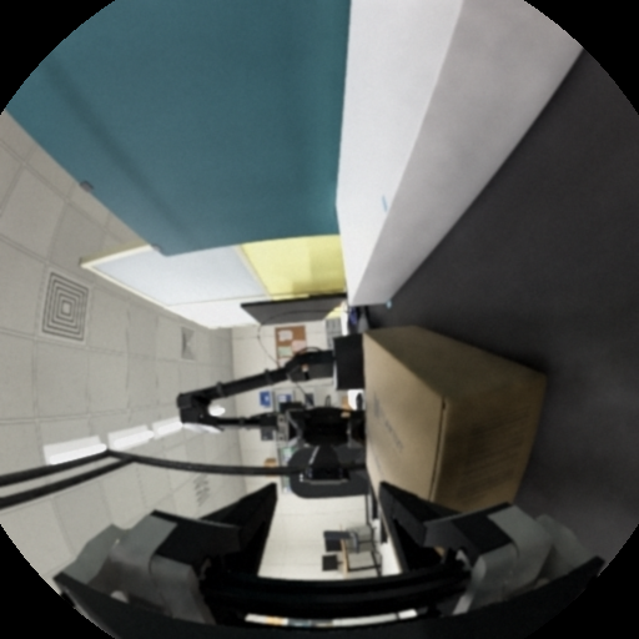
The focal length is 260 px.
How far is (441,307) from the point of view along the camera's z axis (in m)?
0.240

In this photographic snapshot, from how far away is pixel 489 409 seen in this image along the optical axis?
0.338 feet

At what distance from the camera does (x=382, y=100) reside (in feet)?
0.437

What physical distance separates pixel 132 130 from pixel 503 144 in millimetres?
498

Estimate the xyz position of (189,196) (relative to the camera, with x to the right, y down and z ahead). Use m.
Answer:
(-0.288, -0.272, 0.485)

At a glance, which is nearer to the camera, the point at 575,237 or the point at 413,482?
the point at 575,237

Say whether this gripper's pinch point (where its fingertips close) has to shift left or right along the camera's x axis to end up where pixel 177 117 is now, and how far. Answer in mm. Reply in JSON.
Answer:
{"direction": "left", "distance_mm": 229}

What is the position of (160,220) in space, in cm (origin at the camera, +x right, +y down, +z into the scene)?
(-40.1, -25.0, 54.2)

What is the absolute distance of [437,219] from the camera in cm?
18.4

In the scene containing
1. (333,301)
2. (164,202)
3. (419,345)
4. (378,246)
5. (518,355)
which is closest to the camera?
(518,355)

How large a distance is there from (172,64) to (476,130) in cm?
38.1

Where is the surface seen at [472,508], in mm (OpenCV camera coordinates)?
(93, 116, 111)

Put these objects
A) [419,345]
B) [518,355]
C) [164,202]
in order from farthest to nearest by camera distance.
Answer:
1. [164,202]
2. [419,345]
3. [518,355]

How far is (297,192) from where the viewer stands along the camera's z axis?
21.04 inches

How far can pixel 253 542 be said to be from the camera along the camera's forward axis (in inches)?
3.35

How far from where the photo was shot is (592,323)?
2.84 inches

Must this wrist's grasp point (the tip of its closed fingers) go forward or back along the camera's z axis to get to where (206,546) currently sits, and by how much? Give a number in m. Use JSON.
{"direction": "back", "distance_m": 0.072}

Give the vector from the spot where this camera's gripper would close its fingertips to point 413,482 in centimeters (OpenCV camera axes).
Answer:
(5.6, 0.7, 2.1)

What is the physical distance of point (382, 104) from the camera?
0.444 feet

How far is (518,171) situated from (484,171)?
0.080 ft

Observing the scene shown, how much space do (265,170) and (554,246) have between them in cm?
49.7

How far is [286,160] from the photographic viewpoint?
0.431 meters

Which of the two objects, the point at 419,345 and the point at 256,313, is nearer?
the point at 419,345

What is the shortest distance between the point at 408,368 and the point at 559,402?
0.316 ft

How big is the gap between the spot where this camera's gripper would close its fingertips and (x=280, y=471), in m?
0.631
